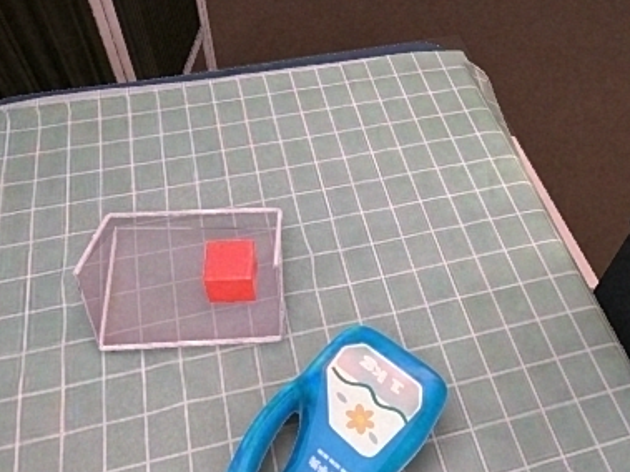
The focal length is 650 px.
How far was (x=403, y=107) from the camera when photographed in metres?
0.900

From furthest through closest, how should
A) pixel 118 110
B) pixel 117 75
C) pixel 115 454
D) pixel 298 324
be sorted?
pixel 117 75
pixel 118 110
pixel 298 324
pixel 115 454

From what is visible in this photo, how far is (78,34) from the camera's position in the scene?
1203 mm

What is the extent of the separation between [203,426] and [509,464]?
29.6cm

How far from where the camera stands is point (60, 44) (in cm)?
116.0

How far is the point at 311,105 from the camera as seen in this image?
904 mm

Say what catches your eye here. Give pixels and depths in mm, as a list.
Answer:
- translucent open container (142, 253): 768 mm
- blue detergent pump bottle (369, 409): 583 mm
- red cube (225, 261): 701 mm

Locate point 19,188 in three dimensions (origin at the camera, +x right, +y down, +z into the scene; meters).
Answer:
(-0.361, -0.061, 0.828)

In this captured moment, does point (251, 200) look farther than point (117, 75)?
No

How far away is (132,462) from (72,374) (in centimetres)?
11.5

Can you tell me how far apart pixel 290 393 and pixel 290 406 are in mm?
12

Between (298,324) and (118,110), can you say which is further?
(118,110)

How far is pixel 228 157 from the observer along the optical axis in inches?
33.54

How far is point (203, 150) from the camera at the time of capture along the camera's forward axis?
2.819 ft

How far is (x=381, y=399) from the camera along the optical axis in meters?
0.588

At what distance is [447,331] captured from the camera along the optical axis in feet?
2.309

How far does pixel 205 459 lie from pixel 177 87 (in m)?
0.520

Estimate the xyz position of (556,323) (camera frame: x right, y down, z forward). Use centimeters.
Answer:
(26.7, 9.7, 70.5)
